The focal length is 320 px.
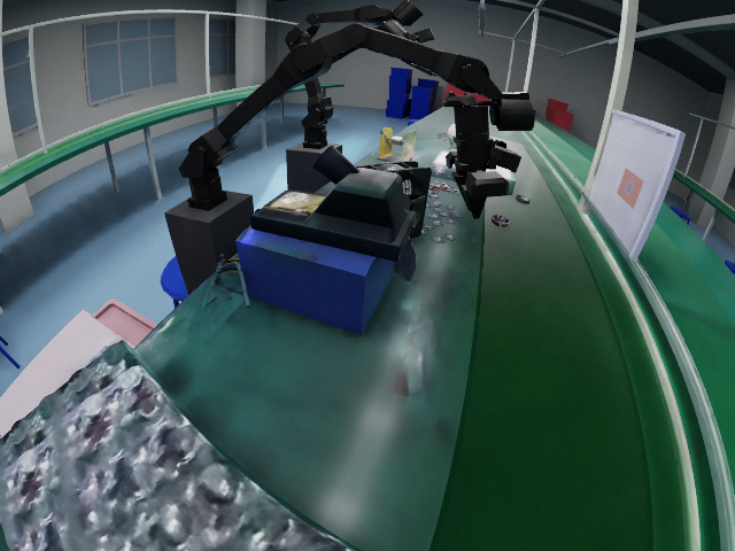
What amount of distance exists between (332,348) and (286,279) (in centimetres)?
8.7

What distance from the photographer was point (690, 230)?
2.769 ft

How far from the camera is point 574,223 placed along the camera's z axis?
66.0cm

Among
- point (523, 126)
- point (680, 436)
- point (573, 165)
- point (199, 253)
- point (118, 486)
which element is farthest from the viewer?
point (573, 165)

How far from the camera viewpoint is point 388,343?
1.105 feet

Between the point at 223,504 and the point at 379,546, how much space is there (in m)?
0.115

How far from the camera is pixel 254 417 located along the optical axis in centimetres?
25.2

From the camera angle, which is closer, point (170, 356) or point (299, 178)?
point (170, 356)

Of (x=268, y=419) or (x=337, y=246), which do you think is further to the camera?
(x=337, y=246)

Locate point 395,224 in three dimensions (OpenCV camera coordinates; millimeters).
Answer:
(27, -49, 301)

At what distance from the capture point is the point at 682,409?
243 millimetres

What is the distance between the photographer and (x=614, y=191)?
1.774ft

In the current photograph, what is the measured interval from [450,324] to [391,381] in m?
0.112

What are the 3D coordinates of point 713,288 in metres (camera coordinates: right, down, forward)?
(0.936, 0.036, 0.489)

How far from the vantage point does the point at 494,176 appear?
438mm

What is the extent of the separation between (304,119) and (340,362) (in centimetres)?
83.8

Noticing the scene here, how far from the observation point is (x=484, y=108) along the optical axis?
16.75 inches
